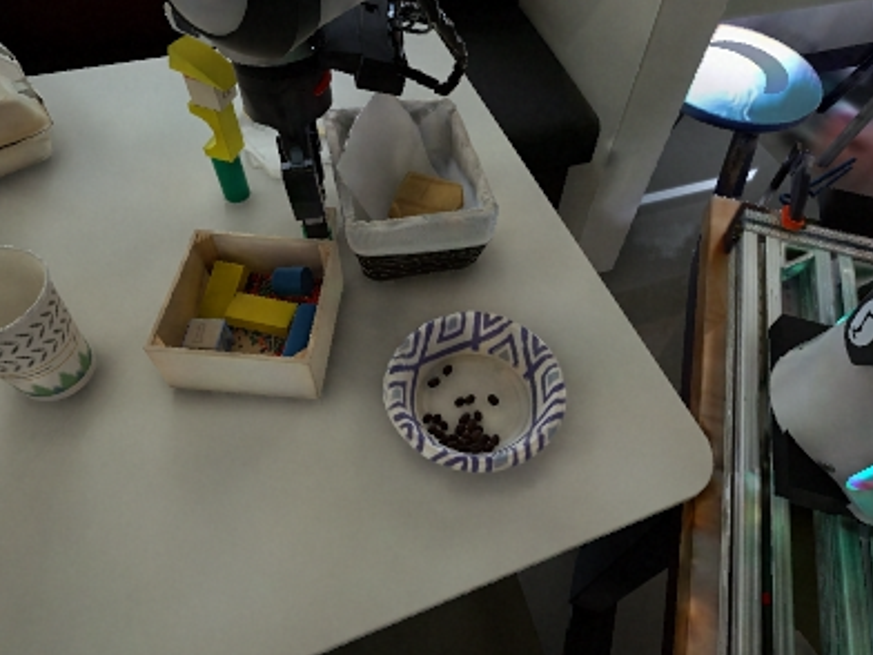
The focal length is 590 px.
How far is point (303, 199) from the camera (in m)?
0.503
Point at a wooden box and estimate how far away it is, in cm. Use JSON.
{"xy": [263, 368], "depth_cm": 47.3}
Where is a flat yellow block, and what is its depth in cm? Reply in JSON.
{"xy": [270, 317], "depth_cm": 53.2}
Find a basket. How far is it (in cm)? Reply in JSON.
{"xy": [473, 226], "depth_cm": 53.4}
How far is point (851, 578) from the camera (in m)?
0.432
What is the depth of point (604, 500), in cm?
47.6
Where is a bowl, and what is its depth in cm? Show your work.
Pixel: (482, 355)
Endpoints: (383, 392), (565, 392)
Size in pixels = 565 − 383 = 182 px
Physical size ≈ 15.1 cm
Distance = focal length × physical size ÷ size in pixels = 590 × 15.1 ÷ 182 = 49.0 cm
